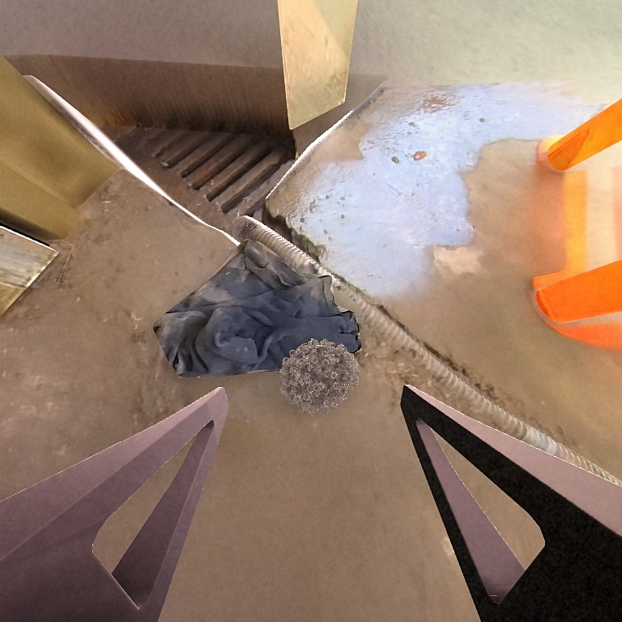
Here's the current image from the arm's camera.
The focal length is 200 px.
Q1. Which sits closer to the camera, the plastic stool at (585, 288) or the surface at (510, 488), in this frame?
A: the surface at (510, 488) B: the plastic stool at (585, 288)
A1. A

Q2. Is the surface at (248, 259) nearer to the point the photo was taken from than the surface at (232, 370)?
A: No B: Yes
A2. A

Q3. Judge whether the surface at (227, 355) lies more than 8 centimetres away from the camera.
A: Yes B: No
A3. A

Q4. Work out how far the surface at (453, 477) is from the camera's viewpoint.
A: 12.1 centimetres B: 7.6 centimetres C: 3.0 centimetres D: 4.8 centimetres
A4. B

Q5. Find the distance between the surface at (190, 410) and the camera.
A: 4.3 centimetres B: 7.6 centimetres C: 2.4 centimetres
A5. B

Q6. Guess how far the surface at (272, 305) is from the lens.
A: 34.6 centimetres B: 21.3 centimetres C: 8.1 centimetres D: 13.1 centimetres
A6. B

